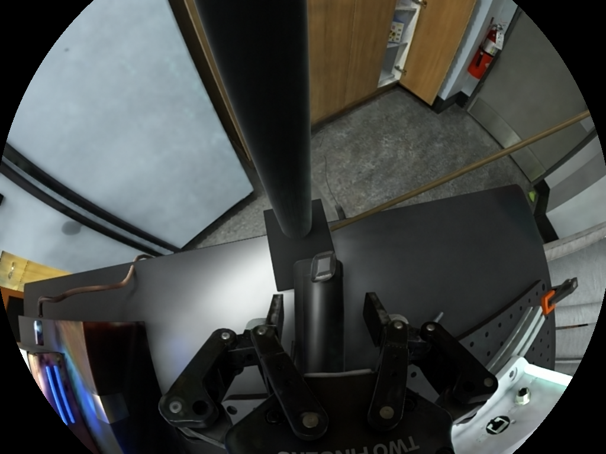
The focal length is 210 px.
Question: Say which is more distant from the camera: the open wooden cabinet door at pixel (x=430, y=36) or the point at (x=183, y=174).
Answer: the open wooden cabinet door at pixel (x=430, y=36)

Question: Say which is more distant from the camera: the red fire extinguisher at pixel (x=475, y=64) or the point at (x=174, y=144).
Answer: the red fire extinguisher at pixel (x=475, y=64)

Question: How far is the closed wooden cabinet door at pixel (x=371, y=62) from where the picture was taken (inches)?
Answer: 36.3 in

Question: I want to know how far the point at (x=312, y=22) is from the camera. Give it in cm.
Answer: 54.7 cm

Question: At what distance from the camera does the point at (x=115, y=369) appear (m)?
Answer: 0.112 m

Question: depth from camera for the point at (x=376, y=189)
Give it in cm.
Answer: 110.5 cm

